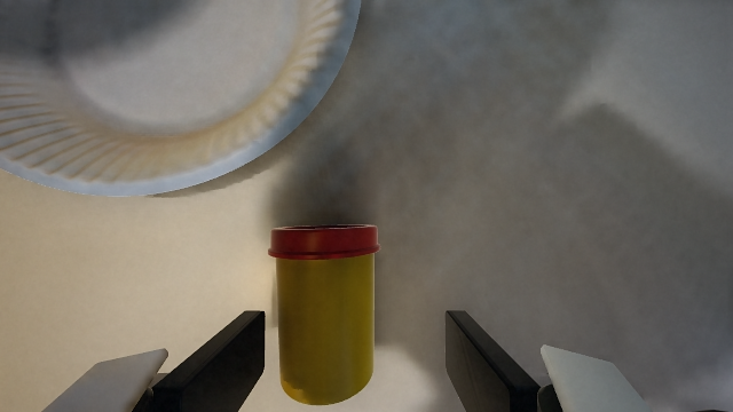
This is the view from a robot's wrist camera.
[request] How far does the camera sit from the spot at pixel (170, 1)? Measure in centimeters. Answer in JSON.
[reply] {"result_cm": 13.4}
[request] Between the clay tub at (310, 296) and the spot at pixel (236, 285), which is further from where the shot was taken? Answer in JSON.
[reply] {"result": "spot at pixel (236, 285)"}
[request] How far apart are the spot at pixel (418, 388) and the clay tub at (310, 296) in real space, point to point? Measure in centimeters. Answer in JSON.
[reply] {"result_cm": 7.7}
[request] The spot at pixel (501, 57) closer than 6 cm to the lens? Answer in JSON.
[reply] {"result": false}
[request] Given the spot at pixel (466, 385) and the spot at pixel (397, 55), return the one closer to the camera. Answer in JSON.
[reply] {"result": "spot at pixel (466, 385)"}
